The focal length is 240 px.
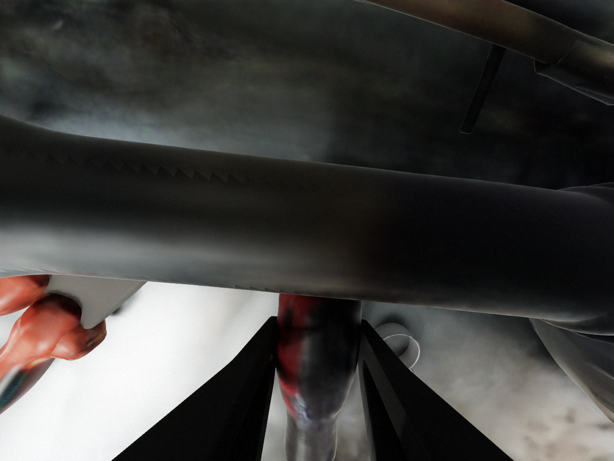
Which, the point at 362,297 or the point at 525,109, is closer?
the point at 362,297

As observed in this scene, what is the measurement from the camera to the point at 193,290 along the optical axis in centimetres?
11.1

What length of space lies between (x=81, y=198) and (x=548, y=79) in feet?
0.544

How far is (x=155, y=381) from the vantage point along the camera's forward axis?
0.395ft

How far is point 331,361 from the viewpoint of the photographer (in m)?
0.085

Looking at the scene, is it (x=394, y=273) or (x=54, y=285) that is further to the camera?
(x=54, y=285)

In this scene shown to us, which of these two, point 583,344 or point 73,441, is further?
point 73,441

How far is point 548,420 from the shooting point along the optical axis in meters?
0.158

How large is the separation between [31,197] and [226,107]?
7.7 cm

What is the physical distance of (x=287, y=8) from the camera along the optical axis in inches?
3.49

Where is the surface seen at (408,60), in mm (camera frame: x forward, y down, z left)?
(97, -69, -41)

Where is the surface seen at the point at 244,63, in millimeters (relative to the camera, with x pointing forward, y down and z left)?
(91, -64, 24)

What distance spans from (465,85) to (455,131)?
0.060 feet

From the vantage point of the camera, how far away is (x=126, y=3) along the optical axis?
0.083 m

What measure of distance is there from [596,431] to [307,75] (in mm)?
293

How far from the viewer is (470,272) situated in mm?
38

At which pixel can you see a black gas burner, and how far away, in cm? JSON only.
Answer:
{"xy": [389, 228], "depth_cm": 3.6}

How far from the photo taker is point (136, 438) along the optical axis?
0.128 m
